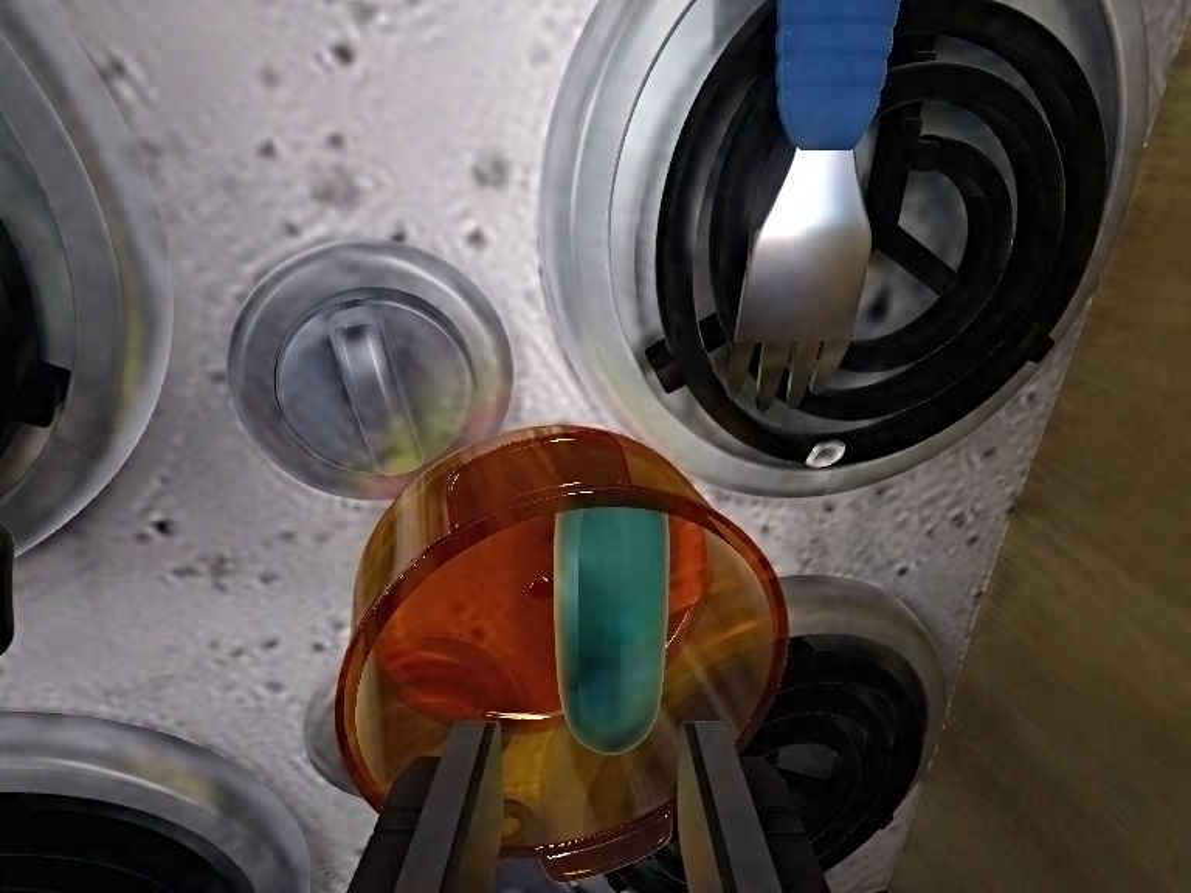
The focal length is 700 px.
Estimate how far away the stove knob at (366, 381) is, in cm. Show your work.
Real size ≈ 3.5 cm
Endpoints: (276, 381), (474, 381)
Size in the image = 474 - 276 = 198 px
Depth = focal length * real size / size in the image = 700 * 3.5 / 198 = 12.4 cm
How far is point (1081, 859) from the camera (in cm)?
20.0
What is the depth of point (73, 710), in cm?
15.8
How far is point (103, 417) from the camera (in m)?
0.121
